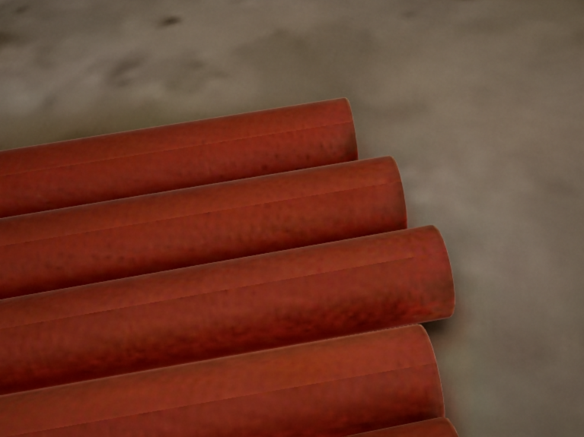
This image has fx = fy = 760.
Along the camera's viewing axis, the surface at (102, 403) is 16.7 cm out.
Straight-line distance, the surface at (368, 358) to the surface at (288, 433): 2.4 cm.
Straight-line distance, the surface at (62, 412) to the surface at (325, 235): 8.3 cm.
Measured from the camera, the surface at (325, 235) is 21.0 cm away.
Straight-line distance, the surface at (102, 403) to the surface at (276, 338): 4.5 cm.
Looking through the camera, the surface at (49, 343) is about 18.6 cm away.
